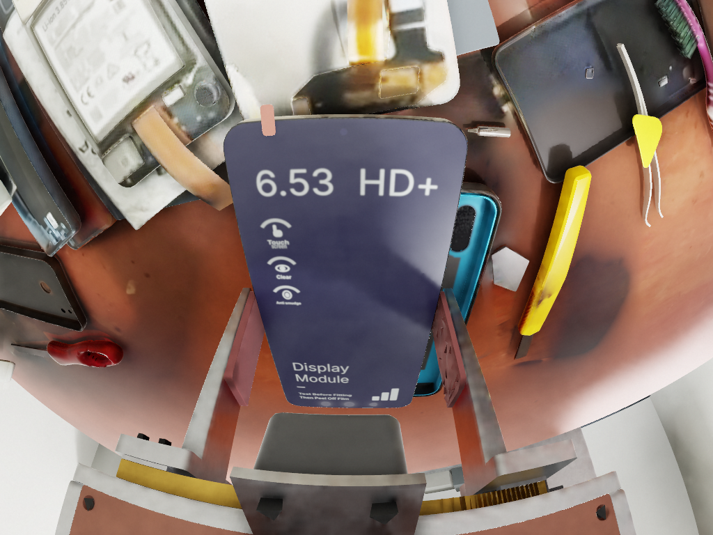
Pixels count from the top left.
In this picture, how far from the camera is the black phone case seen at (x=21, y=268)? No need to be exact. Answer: ~17 cm
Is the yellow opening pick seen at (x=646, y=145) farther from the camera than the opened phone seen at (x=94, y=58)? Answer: Yes
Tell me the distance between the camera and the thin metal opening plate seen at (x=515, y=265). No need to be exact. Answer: ~17 cm
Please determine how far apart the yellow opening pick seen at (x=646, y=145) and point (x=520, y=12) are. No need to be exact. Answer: ~9 cm
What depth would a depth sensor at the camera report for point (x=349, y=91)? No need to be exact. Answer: ~9 cm
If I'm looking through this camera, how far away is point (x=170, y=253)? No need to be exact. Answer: ~17 cm
